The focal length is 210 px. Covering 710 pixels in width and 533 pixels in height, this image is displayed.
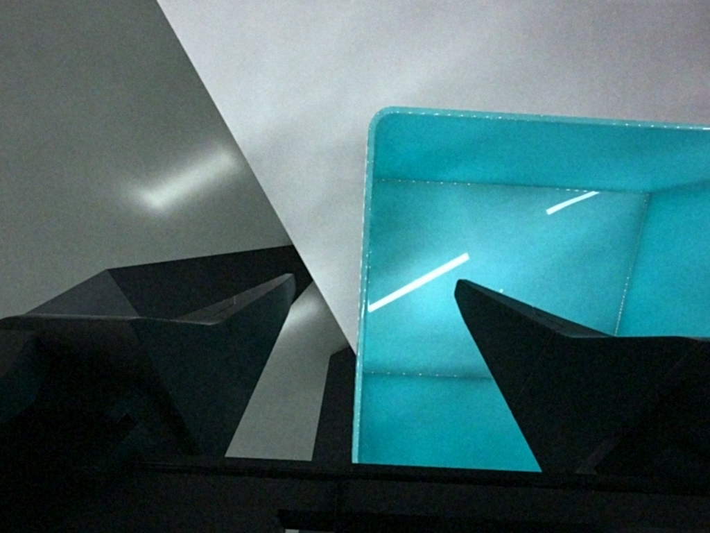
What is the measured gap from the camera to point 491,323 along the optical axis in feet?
0.274

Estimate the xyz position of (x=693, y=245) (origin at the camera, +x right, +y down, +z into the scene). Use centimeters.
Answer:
(29.8, -1.9, 18.3)

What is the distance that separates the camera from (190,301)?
0.223 metres

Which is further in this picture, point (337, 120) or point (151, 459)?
point (337, 120)

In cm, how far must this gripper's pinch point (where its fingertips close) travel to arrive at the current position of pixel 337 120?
17.3

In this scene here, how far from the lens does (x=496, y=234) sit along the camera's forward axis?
0.211m

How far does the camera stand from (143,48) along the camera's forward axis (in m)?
0.751

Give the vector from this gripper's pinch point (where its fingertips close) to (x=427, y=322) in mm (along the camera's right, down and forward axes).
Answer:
(67, 50, 111)

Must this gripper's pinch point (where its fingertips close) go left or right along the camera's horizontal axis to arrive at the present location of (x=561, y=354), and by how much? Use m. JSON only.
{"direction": "right", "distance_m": 0.047}

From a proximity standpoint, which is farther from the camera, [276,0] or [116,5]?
[116,5]

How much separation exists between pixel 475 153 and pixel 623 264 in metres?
0.226

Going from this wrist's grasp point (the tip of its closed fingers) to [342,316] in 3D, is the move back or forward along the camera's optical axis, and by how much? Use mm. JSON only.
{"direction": "forward", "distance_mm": 111}

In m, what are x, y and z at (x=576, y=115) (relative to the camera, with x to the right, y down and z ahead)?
(0.213, -0.145, 0.200)

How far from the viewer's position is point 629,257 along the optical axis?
0.718ft

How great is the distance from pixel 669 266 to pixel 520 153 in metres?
0.204

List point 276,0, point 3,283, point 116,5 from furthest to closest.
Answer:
point 3,283 > point 116,5 > point 276,0

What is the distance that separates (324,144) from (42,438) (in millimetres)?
221

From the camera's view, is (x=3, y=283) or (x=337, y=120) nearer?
(x=337, y=120)

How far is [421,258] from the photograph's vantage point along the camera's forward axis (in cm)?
21.4

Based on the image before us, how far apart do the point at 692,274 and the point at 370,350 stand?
0.297m

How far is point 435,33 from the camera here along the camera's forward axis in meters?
0.188

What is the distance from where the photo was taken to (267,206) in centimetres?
83.5

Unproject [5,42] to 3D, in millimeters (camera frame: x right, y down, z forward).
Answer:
(-1246, -798, 741)

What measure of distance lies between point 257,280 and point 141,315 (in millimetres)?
201

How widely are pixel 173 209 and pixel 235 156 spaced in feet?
1.077

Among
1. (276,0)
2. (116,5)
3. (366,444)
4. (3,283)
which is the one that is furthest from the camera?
(3,283)

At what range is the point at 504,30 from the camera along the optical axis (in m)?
0.189
